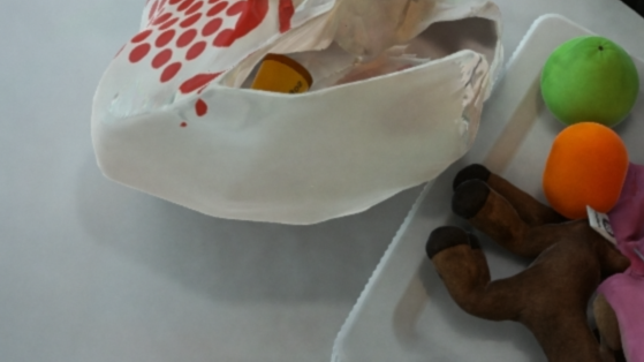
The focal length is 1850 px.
will need to grip the orange fruit at (589, 156), how wide is it
Answer: Approximately 0.2 feet.
Between the round green fruit at (607, 87) and the brown plush toy at (530, 221), how far is it?
Answer: Approximately 0.4 feet.
